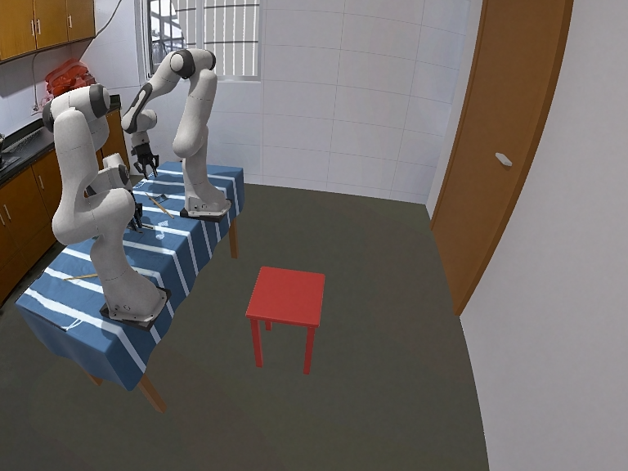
The spot at pixel (320, 279) and the spot at pixel (98, 248): which is further from the camera? Answer: The spot at pixel (320, 279) is the more distant one.
Tell me if the stool seen at (298, 294) is beyond 0.7 m from the camera. True or false? Answer: True
I'd like the distance from the camera to the spot at pixel (190, 186). Round it. Answer: I'd estimate 1.3 m.
0.98 m: is the spot at pixel (307, 325) farther than that from the camera? True or false? Answer: True
Compare the depth of the spot at pixel (48, 105) and the spot at pixel (145, 312); which is closer to the camera? Answer: Should be the spot at pixel (48, 105).
Report the depth value at the spot at pixel (316, 295). Round it. Answer: The depth is 1.4 m.
